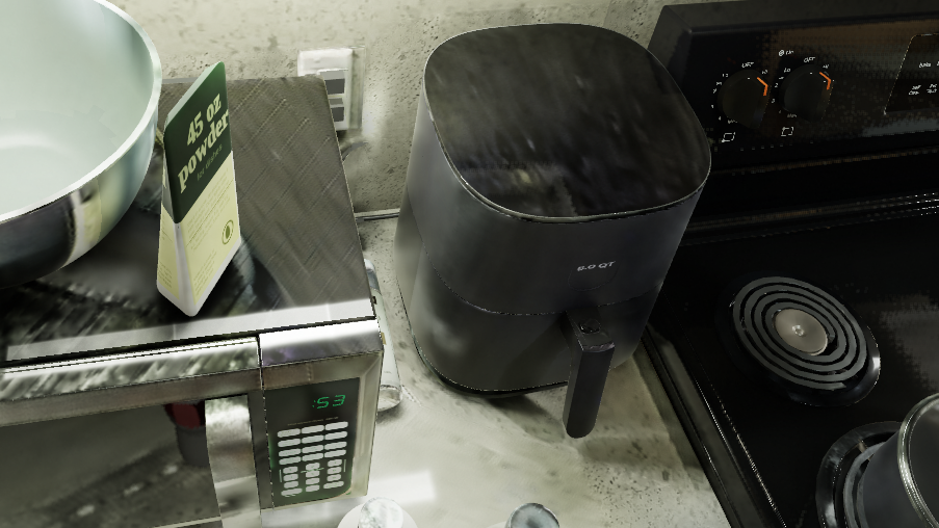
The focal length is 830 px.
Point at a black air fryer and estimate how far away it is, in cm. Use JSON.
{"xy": [613, 160], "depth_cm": 74.9}
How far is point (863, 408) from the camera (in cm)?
88.0
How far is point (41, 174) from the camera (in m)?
0.691
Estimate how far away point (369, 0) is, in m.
0.834
